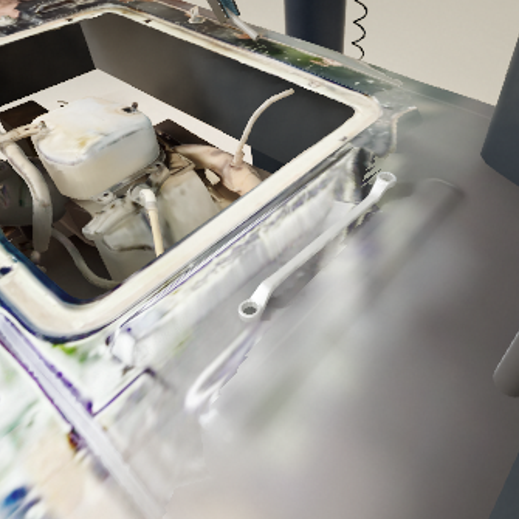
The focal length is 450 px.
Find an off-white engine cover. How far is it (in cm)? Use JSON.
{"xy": [106, 161], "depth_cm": 66.8}
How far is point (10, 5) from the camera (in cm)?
87.9
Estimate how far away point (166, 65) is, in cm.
105.5
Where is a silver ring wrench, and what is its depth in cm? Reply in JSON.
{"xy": [271, 284], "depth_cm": 37.9}
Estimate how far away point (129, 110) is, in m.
0.736
